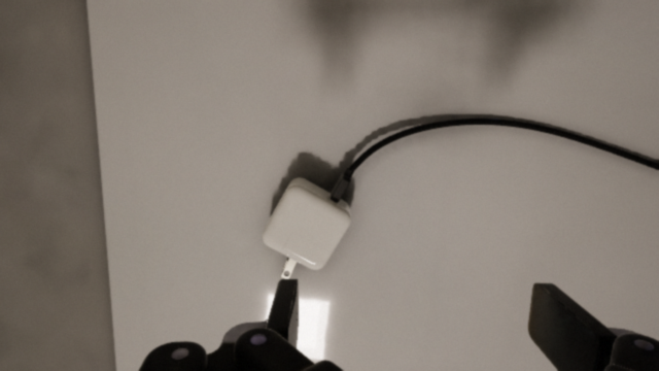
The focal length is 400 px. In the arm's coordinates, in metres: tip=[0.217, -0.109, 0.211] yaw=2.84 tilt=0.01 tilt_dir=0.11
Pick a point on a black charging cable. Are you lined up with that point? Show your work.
Black charging cable: at (395, 137)
Spot straight below the gripper: (377, 211)
Offset right in the picture ≈ 0.008 m
Offset up in the picture ≈ 0.052 m
Picture right, in the arm's axes = (cos(yaw), sin(yaw)) = (cos(2.84), sin(2.84)) = (-0.955, 0.297)
Picture up, in the arm's axes = (-sin(yaw), cos(yaw)) = (-0.297, -0.955)
Move = offset right × picture right + offset up × picture up = 0.008 × (-0.955, 0.297) + 0.052 × (-0.297, -0.955) = (-0.023, -0.047) m
New position = tip + move = (0.217, -0.109) + (-0.023, -0.047) = (0.194, -0.156) m
Length of the move = √((-0.023)² + (-0.047)²) = 0.052 m
Lined up (within 0.02 m)? 0.052 ≥ 0.02, so no
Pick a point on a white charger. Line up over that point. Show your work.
White charger: at (317, 227)
Spot straight below the gripper: (377, 211)
Offset right in the picture ≈ -0.040 m
Offset up in the picture ≈ -0.002 m
Picture right, in the arm's axes = (cos(yaw), sin(yaw)) = (cos(2.84), sin(2.84)) = (-0.955, 0.297)
Picture up, in the arm's axes = (-sin(yaw), cos(yaw)) = (-0.297, -0.955)
Move = offset right × picture right + offset up × picture up = -0.040 × (-0.955, 0.297) + (-0.002) × (-0.297, -0.955) = (0.039, -0.010) m
New position = tip + move = (0.217, -0.109) + (0.039, -0.010) = (0.256, -0.119) m
Length of the move = √(0.039² + (-0.010)²) = 0.040 m
Already lined up (within 0.02 m)? 0.040 ≥ 0.02, so no
